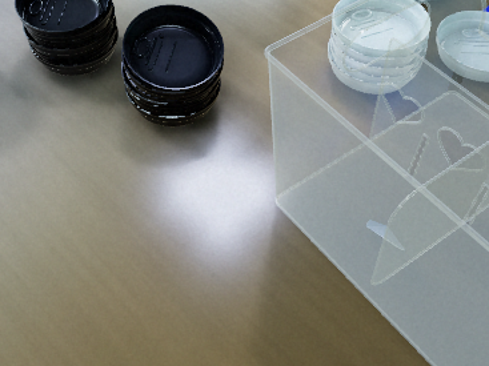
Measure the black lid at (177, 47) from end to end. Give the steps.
Actual size: about 8.3 cm
Opposite edges: (122, 47), (223, 47)
Size in the image = 223 - 122 = 101 px
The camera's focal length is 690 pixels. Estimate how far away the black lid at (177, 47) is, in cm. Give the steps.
Depth = focal length * actual size / size in the image = 690 * 8.3 / 101 = 56.7 cm
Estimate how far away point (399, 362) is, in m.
0.451
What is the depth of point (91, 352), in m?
0.459
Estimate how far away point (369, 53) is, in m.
0.581
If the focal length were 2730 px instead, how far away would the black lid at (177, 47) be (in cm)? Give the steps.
Depth = focal length * actual size / size in the image = 2730 * 8.3 / 101 = 224.3 cm
